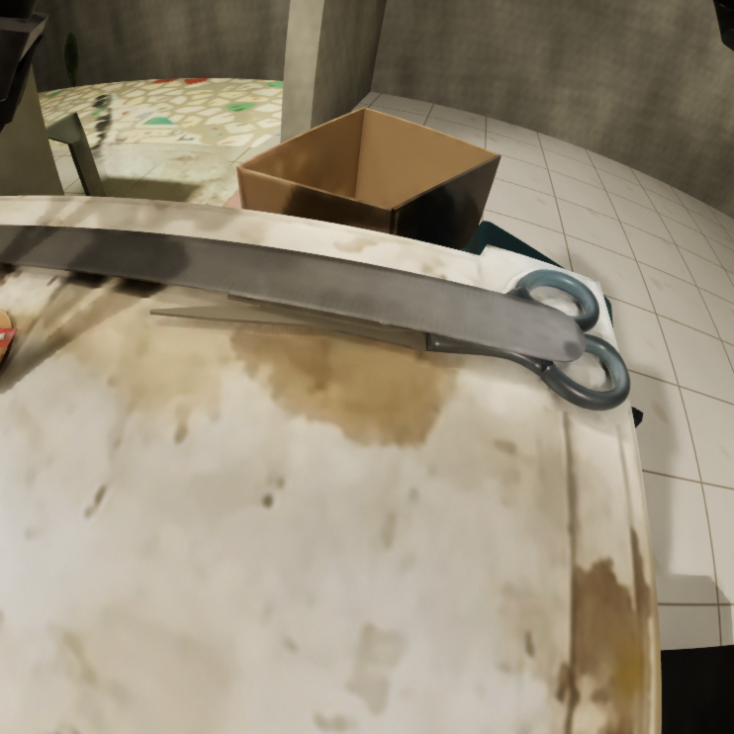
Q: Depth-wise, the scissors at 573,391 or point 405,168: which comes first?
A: scissors at 573,391
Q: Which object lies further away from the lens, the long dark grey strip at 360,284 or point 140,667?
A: long dark grey strip at 360,284
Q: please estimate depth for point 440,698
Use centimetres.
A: 8.5
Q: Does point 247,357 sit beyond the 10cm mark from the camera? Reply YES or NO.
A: YES
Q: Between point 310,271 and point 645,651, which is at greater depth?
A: point 310,271
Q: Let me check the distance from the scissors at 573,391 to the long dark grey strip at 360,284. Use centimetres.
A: 8.5
